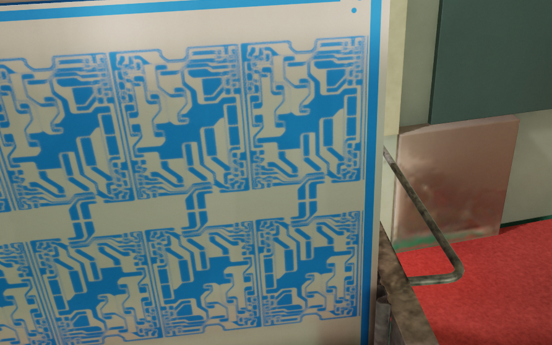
Q1. Could you figure out which of the rusty metal rack seen at <406, 336> and point <396, 131> is farther away?
a. the rusty metal rack seen at <406, 336>
b. point <396, 131>
A1. b.

Q2. Which object lies further away from the lens, point <440, 196> or point <15, 272>?
a. point <15, 272>
b. point <440, 196>
A2. b.

Q3. Point <85, 278> — depth?
a. 133 mm
b. 254 mm
c. 488 mm
d. 934 mm
A3. b.

